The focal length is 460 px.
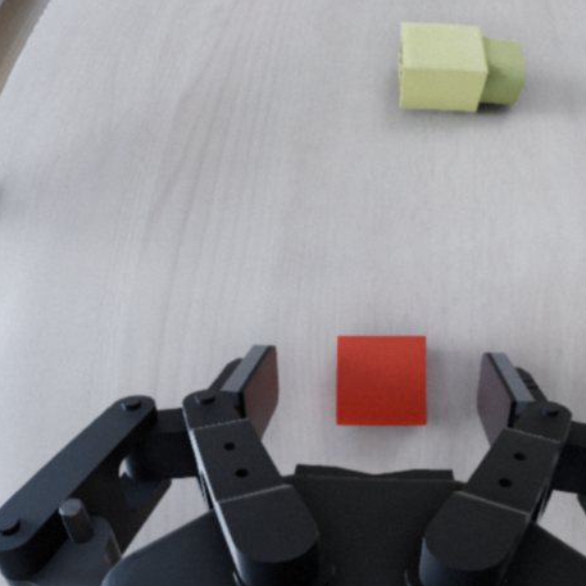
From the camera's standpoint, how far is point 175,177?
0.217 meters

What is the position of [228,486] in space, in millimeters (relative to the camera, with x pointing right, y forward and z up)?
(-11, 71, -31)

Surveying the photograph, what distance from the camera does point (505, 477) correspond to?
0.220 feet

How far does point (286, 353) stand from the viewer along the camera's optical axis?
0.186m

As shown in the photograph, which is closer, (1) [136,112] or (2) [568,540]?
(2) [568,540]

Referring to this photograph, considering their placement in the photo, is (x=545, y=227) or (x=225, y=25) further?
(x=225, y=25)

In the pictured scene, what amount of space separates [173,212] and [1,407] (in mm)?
136

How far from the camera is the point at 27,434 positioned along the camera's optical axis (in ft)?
0.655

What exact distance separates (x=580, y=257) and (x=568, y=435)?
0.113m

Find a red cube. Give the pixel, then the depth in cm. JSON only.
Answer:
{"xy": [386, 369], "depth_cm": 14.8}

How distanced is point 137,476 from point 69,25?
0.315m

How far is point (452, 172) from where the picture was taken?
0.193 m

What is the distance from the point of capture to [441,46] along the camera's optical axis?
0.177m

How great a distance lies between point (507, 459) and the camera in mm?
72

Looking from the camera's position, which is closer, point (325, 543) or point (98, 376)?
point (325, 543)

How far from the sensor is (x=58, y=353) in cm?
20.6

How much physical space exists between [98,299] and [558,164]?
226 mm

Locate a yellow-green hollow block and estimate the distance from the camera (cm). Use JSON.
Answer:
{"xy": [467, 73], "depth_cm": 17.4}

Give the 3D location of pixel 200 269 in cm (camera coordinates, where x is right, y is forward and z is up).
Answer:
(-4.1, 20.2, 1.0)
